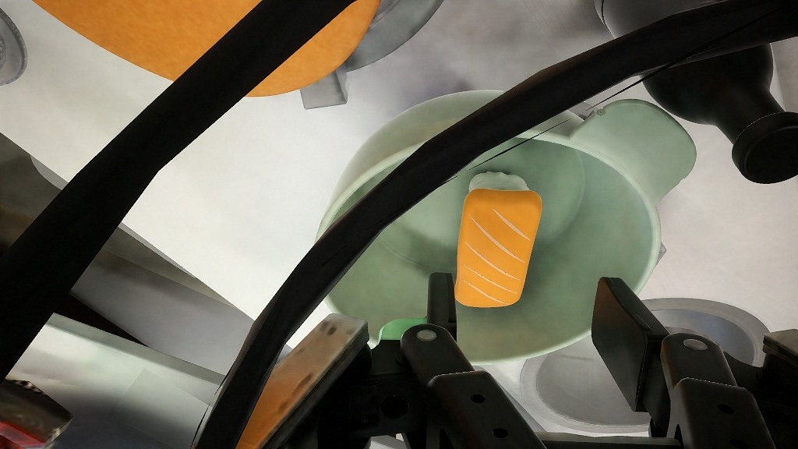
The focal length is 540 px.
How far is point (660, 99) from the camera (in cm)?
15.4
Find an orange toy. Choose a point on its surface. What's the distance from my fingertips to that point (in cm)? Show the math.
Where the fingertips would meet: at (520, 300), depth ≈ 16.8 cm
Orange toy: at (487, 216), depth ≈ 19.1 cm
Forward = object depth - fingertip depth = 19.1 - 16.8 = 2.3 cm
Right of the fingertips ≈ -0.7 cm
Down from the fingertips ≈ -2.6 cm
Straight-line distance = √(forward² + right² + down²) = √(2.3² + (-0.7)² + (-2.6)²) = 3.5 cm
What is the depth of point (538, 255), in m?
0.242
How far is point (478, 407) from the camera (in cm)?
9.0
